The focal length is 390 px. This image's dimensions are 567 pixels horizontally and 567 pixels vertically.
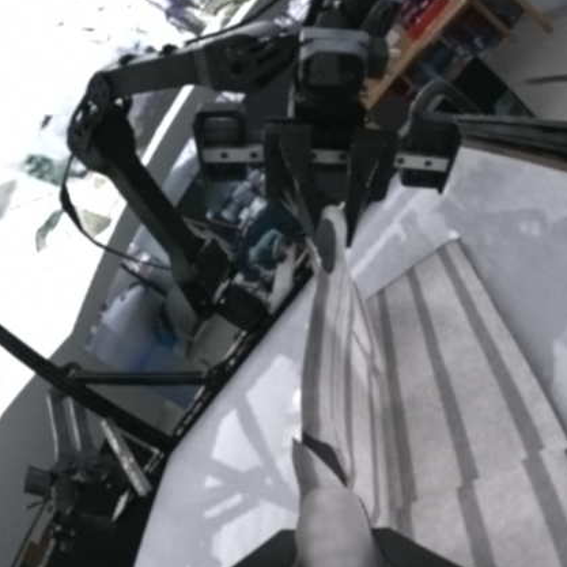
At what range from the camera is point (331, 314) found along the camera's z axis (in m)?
0.165

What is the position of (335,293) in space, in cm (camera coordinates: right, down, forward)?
(2.3, 0.4, 17.6)

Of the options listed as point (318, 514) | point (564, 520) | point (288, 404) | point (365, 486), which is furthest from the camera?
point (288, 404)

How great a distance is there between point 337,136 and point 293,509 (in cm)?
25.3

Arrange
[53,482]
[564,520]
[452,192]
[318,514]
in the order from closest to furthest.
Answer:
[318,514] → [564,520] → [452,192] → [53,482]

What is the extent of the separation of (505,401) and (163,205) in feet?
1.561

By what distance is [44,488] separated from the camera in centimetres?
68.8

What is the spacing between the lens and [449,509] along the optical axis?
0.366 feet

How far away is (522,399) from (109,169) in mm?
490

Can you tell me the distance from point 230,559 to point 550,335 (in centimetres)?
28.3

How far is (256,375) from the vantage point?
0.503 meters

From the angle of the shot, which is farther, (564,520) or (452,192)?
(452,192)

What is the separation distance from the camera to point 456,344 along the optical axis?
0.569 feet

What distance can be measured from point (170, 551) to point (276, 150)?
1.505 feet

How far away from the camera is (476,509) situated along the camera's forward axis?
0.104 metres

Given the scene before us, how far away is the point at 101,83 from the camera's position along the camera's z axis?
0.357m

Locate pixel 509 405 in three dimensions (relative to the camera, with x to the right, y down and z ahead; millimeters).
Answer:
(85, 47, 126)

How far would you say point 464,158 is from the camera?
1.029 ft

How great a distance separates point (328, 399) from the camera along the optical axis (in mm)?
123

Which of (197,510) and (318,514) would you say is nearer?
(318,514)

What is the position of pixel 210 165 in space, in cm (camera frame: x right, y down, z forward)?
(-5.4, -8.5, 27.0)

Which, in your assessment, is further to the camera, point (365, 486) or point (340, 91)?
point (340, 91)

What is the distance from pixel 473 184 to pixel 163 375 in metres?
0.564
